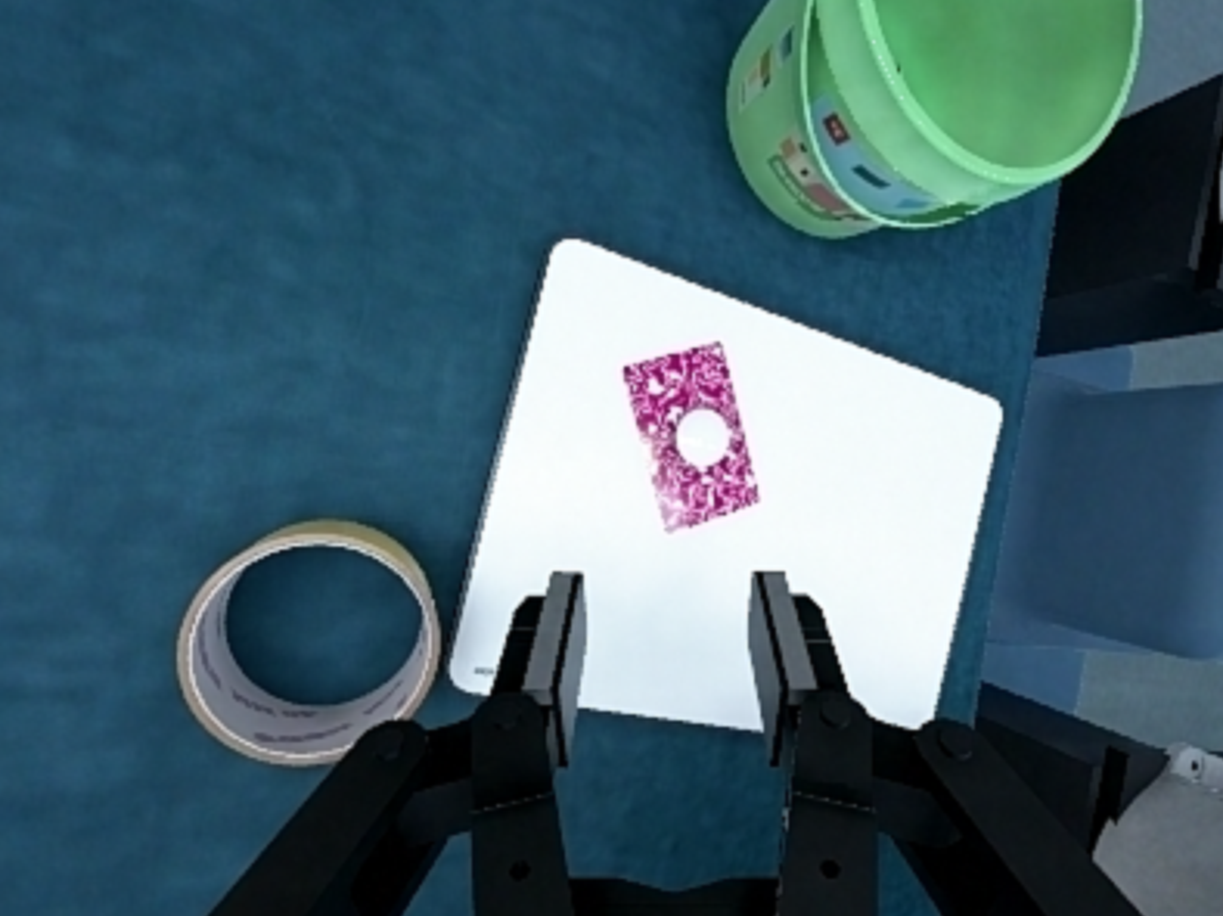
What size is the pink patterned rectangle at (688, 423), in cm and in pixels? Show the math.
True size: about 8.5 cm
Endpoints: (671, 354), (713, 518)
Apparent size = sqrt((713 - 671)^2 + (518 - 354)^2) = 169 px
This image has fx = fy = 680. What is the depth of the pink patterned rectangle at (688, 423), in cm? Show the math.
Depth = focal length * true size / apparent size = 680 * 8.5 / 169 = 34.2 cm
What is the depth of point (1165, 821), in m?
0.46
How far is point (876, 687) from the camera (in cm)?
40.1
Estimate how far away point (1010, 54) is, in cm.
32.9
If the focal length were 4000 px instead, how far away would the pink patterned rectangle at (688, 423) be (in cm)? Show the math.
Depth = focal length * true size / apparent size = 4000 * 8.5 / 169 = 201.2 cm
